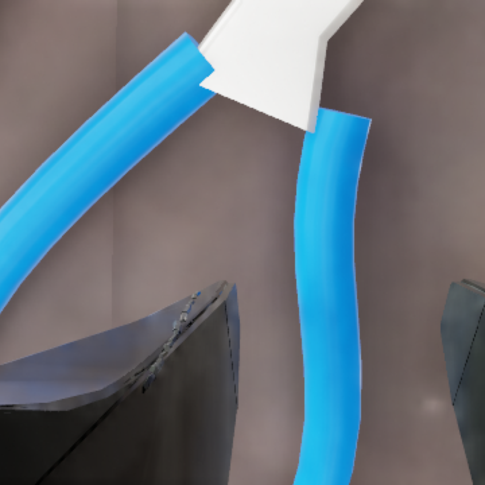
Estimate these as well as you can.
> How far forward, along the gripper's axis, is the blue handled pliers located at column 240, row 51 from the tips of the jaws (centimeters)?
About 2.7 centimeters.
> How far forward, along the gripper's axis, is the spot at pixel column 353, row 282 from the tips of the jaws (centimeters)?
About 0.9 centimeters.
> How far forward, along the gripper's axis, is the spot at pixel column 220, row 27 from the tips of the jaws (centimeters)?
About 2.9 centimeters.
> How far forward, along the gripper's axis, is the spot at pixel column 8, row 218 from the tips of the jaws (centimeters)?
About 1.3 centimeters.
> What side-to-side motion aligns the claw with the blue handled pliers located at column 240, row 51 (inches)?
Left by 0.6 inches.
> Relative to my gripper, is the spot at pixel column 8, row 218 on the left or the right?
Left.
